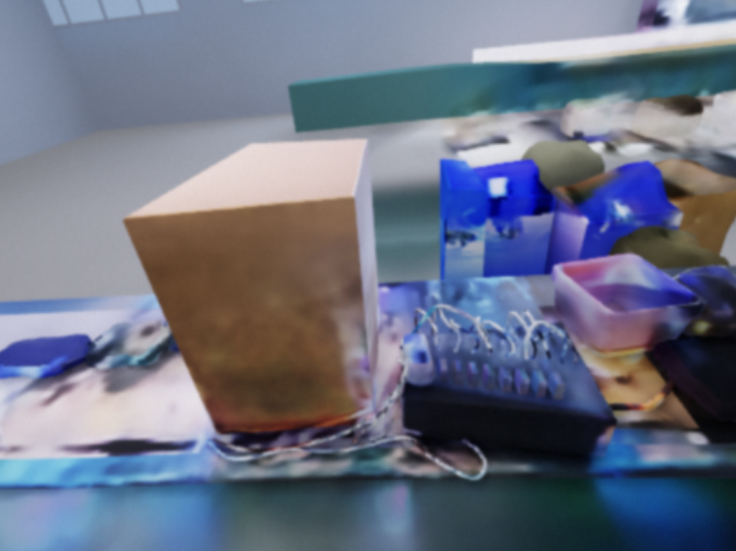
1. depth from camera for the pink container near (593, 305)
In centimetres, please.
The pink container near (593, 305) sits 61.8 cm from the camera.
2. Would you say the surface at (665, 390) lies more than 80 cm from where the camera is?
no
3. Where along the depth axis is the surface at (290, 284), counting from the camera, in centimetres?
Looking through the camera, the surface at (290, 284) is about 44.1 cm away.
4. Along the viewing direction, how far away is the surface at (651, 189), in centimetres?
The distance between the lens and the surface at (651, 189) is 143.6 cm.
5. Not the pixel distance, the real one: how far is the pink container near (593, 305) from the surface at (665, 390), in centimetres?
As the crow flies, the pink container near (593, 305) to the surface at (665, 390) is 14.9 cm.
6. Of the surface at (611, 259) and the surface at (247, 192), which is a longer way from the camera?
Between the surface at (611, 259) and the surface at (247, 192), the one lying at greater depth is the surface at (611, 259).
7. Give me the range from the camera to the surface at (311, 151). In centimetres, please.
The surface at (311, 151) has a depth from the camera of 57.5 cm.
